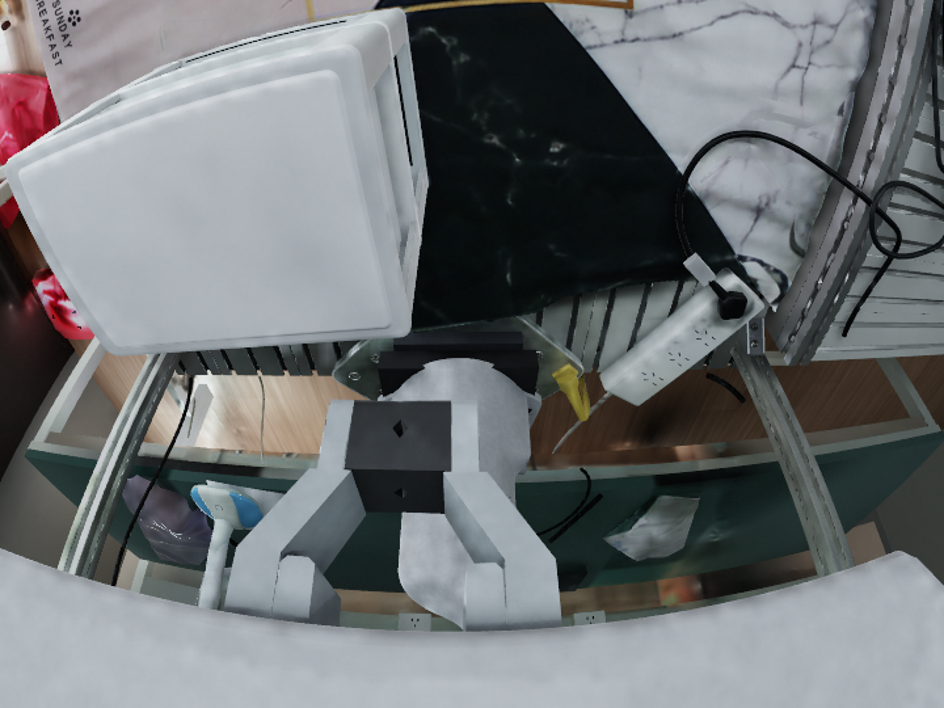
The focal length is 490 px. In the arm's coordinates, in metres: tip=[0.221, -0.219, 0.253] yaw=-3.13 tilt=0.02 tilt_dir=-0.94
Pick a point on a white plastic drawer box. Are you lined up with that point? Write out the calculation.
White plastic drawer box: pixel (300, 175)
Going straight down, the gripper lands at: (446, 63)
Offset right in the picture ~ -0.063 m
Offset up in the picture ~ -0.010 m
Picture right, in the arm's axes = (cos(yaw), sin(yaw)) = (cos(-3.13), sin(-3.13)) = (-1.000, -0.012)
Picture up, in the arm's axes = (-sin(yaw), cos(yaw)) = (0.012, -1.000)
Move = offset right * picture right + offset up * picture up = -0.063 * (-1.000, -0.012) + (-0.010) * (0.012, -1.000) = (0.063, 0.011) m
Goal = tip + move = (0.221, -0.219) + (0.063, 0.011) = (0.284, -0.208) m
Distance to move = sqrt(0.063**2 + 0.011**2) = 0.064 m
Lined up (within 0.02 m)? 0.064 >= 0.02, so no
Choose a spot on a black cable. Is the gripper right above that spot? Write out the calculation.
Black cable: pixel (751, 133)
Going straight down, the gripper lands at: (446, 63)
Offset right in the picture ~ 0.281 m
Offset up in the picture ~ -0.031 m
Picture right, in the arm's axes = (cos(yaw), sin(yaw)) = (cos(-3.13), sin(-3.13)) = (-1.000, -0.012)
Picture up, in the arm's axes = (-sin(yaw), cos(yaw)) = (0.012, -1.000)
Move = offset right * picture right + offset up * picture up = 0.281 * (-1.000, -0.012) + (-0.031) * (0.012, -1.000) = (-0.281, 0.028) m
Goal = tip + move = (0.221, -0.219) + (-0.281, 0.028) = (-0.060, -0.191) m
Distance to move = sqrt((-0.281)**2 + 0.028**2) = 0.282 m
Lined up (within 0.02 m)? 0.282 >= 0.02, so no
